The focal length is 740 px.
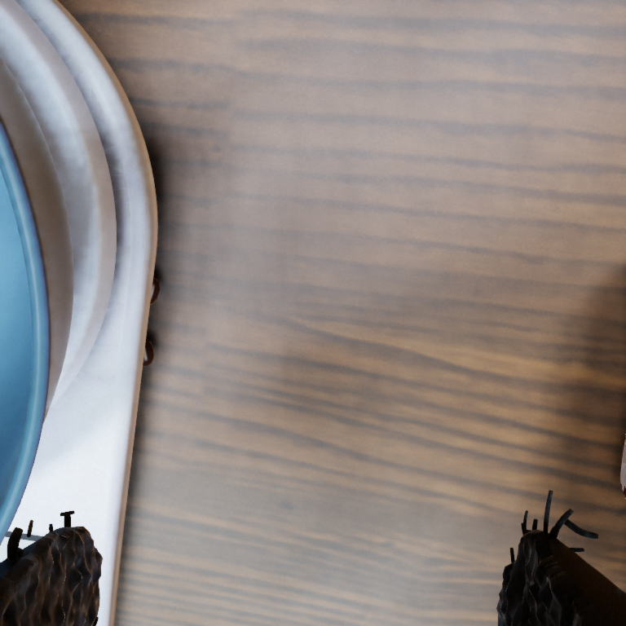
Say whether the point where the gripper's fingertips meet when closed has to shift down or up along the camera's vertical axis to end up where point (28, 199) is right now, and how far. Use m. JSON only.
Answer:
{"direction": "up", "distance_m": 0.051}

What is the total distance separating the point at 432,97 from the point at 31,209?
0.430 ft

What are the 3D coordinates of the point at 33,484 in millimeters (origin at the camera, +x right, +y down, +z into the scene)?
(-80, 49, 212)

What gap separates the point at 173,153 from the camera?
0.21 metres

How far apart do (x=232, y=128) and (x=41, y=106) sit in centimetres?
5.6

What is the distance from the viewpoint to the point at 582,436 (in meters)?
0.23

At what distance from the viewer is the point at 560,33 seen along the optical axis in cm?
20.5

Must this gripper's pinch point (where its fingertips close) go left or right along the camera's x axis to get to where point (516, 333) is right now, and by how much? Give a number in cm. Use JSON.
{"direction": "right", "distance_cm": 6.4}

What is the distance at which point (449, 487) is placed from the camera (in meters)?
0.24

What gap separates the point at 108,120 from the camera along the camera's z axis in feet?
0.61

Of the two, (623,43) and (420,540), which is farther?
(420,540)

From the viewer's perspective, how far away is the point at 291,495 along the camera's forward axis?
239mm

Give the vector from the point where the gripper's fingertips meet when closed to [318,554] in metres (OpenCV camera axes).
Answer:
(0.004, 0.046, 0.147)

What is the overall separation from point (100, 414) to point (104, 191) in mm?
63

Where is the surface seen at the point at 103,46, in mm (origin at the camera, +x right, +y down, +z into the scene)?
(-58, -74, 206)

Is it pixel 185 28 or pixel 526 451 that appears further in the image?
pixel 526 451

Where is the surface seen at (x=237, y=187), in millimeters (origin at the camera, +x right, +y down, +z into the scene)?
(-22, -36, 215)

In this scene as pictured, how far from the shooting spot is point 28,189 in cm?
11.3

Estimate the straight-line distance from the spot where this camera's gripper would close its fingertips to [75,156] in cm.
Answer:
11.7

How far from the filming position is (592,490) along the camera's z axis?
0.24 meters

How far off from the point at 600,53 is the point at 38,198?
0.16 m

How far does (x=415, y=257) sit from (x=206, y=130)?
7.1 cm

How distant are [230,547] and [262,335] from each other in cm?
7.3

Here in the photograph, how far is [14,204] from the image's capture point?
0.11 meters
